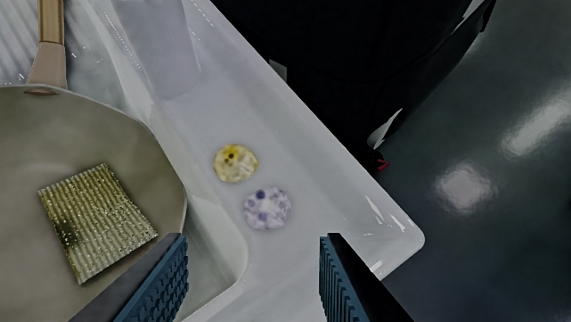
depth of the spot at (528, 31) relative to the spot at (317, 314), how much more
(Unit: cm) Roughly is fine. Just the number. 86
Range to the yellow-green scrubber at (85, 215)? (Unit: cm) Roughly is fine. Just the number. 38
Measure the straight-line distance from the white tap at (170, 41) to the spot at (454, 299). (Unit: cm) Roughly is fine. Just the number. 73
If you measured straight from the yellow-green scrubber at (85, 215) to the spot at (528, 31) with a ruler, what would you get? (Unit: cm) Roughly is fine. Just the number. 133
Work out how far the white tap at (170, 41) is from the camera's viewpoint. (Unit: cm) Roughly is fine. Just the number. 26
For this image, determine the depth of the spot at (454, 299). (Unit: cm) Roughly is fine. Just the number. 69
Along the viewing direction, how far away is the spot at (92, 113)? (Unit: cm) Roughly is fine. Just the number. 41
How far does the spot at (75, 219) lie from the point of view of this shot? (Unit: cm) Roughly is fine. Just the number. 38
